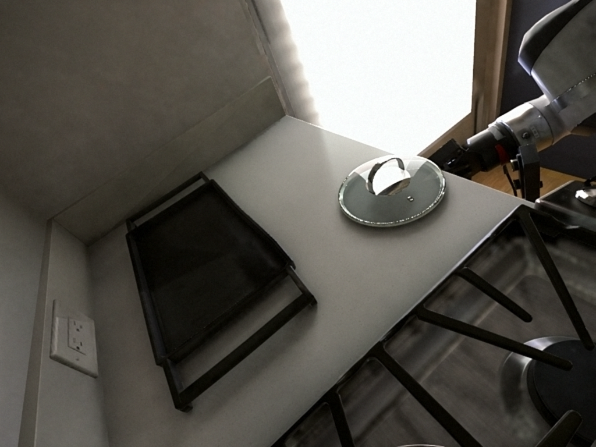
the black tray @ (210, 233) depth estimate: 60 cm.
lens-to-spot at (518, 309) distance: 29 cm.
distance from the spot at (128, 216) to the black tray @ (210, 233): 31 cm.
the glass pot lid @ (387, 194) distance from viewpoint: 49 cm.
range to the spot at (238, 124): 82 cm.
